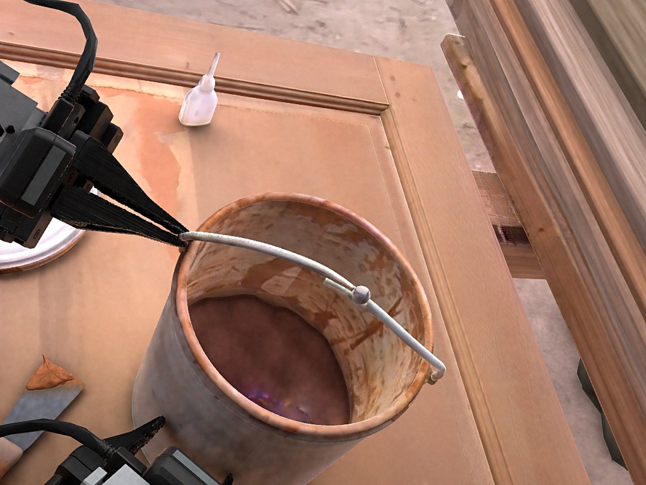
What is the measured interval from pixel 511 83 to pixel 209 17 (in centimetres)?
141.4

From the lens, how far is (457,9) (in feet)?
3.751

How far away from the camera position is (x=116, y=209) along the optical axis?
39.3cm

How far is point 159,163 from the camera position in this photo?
694 millimetres

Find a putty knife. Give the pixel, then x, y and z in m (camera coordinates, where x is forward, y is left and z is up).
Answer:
(56, 384), at (0.525, 0.210, -0.111)

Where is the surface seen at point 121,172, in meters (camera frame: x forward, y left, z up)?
(0.392, 0.118, 0.041)

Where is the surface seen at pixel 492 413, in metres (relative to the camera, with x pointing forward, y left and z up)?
(0.669, -0.170, -0.171)

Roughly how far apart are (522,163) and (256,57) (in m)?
0.402

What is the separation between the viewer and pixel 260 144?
0.765 m

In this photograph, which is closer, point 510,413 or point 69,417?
point 69,417

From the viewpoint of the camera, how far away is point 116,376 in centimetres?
55.2

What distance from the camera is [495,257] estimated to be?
799 mm

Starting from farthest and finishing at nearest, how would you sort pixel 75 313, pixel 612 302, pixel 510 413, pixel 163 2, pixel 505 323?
pixel 163 2 > pixel 612 302 > pixel 505 323 > pixel 510 413 > pixel 75 313

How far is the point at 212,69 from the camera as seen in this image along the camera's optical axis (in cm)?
68.5

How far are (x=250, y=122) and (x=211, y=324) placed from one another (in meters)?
0.301

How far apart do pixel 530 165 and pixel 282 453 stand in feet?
2.179

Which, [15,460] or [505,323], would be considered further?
[505,323]

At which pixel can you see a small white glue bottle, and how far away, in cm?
(194, 104), 71.2 cm

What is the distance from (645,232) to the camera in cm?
85.6
